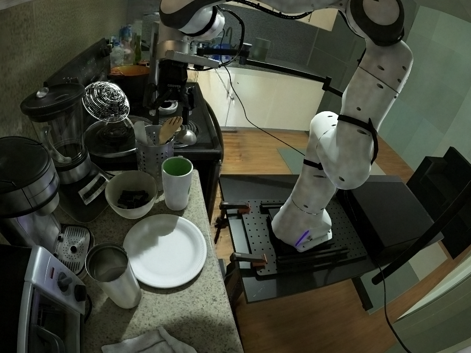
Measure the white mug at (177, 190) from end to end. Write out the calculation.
Real size ≈ 16.1 cm
Opposite edges: (177, 156), (177, 210)
Size in the image = 210 − 156 = 54 px
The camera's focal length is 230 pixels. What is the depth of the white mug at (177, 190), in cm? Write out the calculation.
Depth = focal length × real size / size in the image = 230 × 16.1 / 54 = 68.6 cm
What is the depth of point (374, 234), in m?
0.746
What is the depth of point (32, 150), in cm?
31.1
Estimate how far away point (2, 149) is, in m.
0.282
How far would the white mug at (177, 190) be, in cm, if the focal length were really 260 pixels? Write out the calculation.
Depth = focal length × real size / size in the image = 260 × 16.1 / 54 = 77.5 cm
